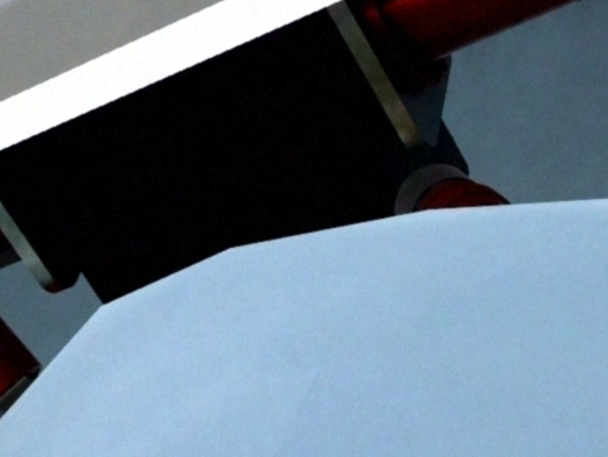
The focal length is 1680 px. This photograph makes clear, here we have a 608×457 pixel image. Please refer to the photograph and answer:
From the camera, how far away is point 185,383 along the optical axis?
0.318 metres

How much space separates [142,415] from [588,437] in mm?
100

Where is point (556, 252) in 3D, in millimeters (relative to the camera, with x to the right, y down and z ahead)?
(47, 4, 317)

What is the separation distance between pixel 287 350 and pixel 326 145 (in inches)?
39.42

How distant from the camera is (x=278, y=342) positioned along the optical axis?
1.014 ft

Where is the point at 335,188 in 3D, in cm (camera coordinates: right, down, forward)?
(2.5, -3.1, 132.1)

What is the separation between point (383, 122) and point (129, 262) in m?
0.242

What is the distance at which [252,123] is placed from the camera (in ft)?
4.268

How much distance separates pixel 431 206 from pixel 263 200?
0.289 meters

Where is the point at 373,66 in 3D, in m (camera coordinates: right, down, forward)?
(0.052, -0.120, 1.253)

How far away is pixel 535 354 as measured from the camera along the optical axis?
27.7 centimetres

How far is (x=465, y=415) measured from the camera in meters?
0.257

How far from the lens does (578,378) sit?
10.51 inches

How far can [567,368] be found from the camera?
27.1cm

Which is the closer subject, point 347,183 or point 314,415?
point 314,415

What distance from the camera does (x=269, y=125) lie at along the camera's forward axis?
4.263 ft

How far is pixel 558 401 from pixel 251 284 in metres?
0.115

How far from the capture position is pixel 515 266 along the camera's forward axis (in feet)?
1.020

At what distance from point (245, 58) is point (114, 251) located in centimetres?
21.9
